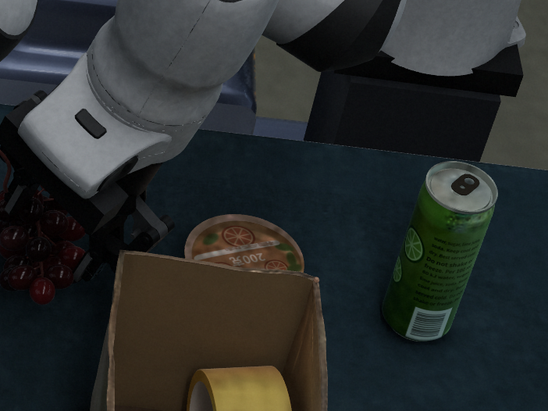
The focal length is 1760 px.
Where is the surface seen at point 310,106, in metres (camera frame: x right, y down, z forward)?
(0.057, -0.154, 2.739)

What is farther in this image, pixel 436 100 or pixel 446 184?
pixel 436 100

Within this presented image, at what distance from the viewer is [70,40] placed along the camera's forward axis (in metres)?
1.596

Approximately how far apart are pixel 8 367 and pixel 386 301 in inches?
11.66

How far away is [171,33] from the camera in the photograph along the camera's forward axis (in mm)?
1038

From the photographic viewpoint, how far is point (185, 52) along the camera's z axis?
3.429 ft

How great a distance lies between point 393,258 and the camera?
55.97 inches

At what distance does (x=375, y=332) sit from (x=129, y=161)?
1.093ft

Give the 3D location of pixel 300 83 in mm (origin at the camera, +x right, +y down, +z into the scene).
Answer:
(41, -193, 2777)

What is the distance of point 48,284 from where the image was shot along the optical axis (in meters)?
1.249

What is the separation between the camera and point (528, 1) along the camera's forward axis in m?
3.060

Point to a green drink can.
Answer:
(453, 196)

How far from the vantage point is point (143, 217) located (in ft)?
3.938

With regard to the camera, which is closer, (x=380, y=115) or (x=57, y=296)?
(x=57, y=296)

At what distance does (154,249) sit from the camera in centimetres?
137.8

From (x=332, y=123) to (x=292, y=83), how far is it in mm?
1125

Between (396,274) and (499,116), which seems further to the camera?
(499,116)

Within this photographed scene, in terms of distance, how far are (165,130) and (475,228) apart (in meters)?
0.278
